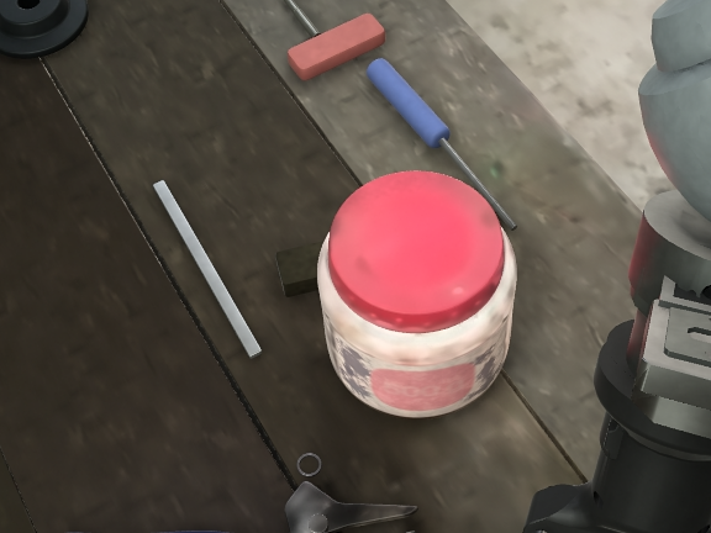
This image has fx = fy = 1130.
1. Depth reading at the red block at x=327, y=57 (centimeters)?
85.9cm
2. Depth reading at the flat metal strip at x=233, y=317 (centimeters)?
74.7cm
3. Depth reading at the point at x=29, y=391 (centimeters)?
72.9cm
4. Depth reading at the blue handled pliers at x=317, y=513 (centimeters)?
65.9cm
5. Depth reading at the point at x=506, y=280 (centimeters)?
64.3cm
6. Depth reading at the blue screwdriver at x=394, y=84 (centimeters)?
83.4cm
7. Can you tell if the point at x=705, y=163 is more than 70cm away from the camera? Reply YES or NO.
NO
8. In terms of distance from the camera, does the point at x=142, y=353 exceed the point at x=604, y=386? Reply YES or NO.
YES
